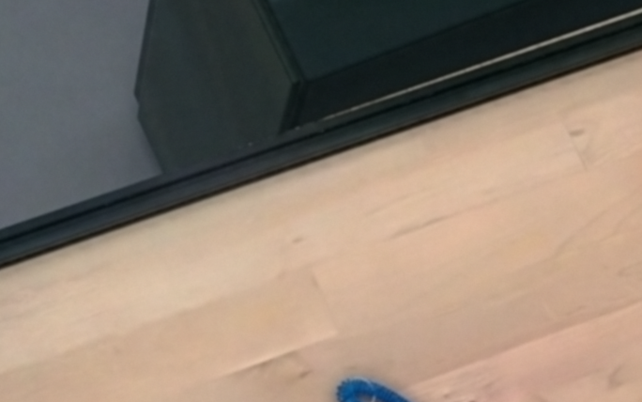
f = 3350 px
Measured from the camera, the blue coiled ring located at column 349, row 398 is 2.08 m away.
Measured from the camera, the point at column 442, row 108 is 2.14 m away.
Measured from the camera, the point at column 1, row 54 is 3.06 m away.
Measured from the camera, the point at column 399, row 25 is 2.49 m away.
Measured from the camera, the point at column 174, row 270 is 2.10 m away.
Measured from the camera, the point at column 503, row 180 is 2.15 m away.
